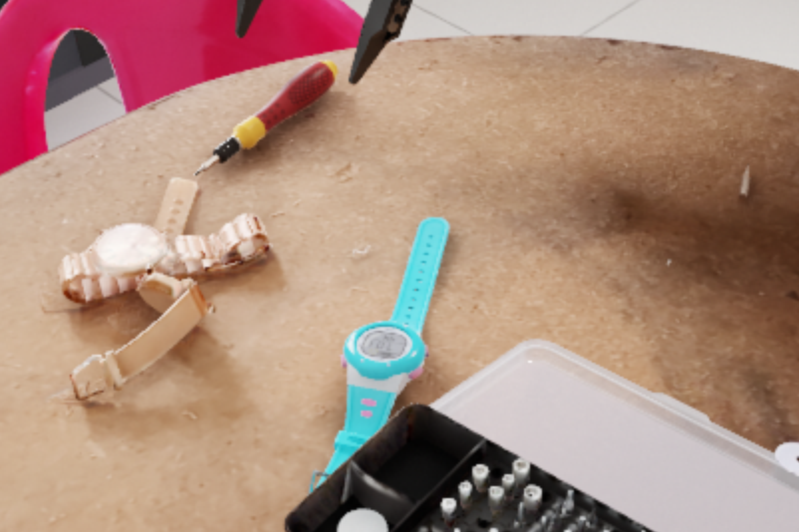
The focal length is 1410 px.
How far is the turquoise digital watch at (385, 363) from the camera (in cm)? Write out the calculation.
Real size ≈ 3.8 cm
Endpoints: (346, 338), (412, 380)
Size in the image = √((412 - 346)² + (380 - 338)²) = 78 px
Depth = focal length × real size / size in the image = 1410 × 3.8 / 78 = 68.7 cm
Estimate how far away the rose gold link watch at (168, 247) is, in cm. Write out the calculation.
Real size ≈ 11.0 cm
Endpoints: (59, 276), (262, 224)
Size in the image = √((262 - 59)² + (276 - 224)²) = 210 px
Depth = focal length × real size / size in the image = 1410 × 11.0 / 210 = 73.9 cm
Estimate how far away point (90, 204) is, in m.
0.81
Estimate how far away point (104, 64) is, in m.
2.65
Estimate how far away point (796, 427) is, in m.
0.65
